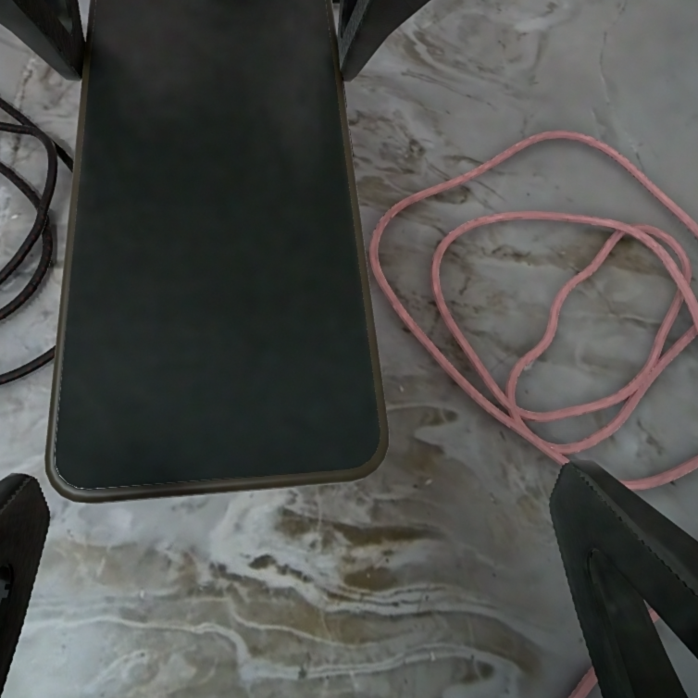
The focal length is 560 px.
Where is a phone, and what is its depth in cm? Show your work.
Position in the image: (226, 205)
Edge pixels: (65, 244), (360, 219)
Apparent size = sqrt((360 - 65)**2 + (244 - 219)**2) = 296 px
Real size ~ 7.6 cm
Depth = focal length * real size / apparent size = 560 * 7.6 / 296 = 14.4 cm
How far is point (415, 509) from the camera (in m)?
0.231
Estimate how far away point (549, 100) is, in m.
0.318
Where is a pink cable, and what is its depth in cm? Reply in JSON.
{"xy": [654, 365], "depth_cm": 25.5}
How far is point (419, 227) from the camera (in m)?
0.283
